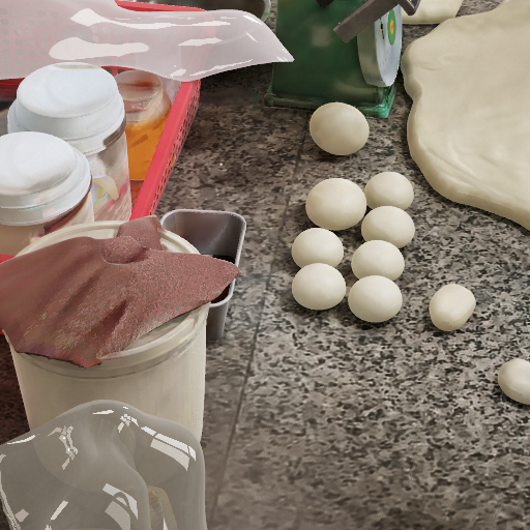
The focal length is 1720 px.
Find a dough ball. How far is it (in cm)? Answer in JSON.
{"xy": [340, 133], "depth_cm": 187.7}
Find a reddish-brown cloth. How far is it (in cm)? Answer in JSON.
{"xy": [69, 280], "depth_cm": 143.9}
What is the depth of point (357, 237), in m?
1.805
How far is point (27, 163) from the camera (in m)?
1.630
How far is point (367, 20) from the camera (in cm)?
172.9
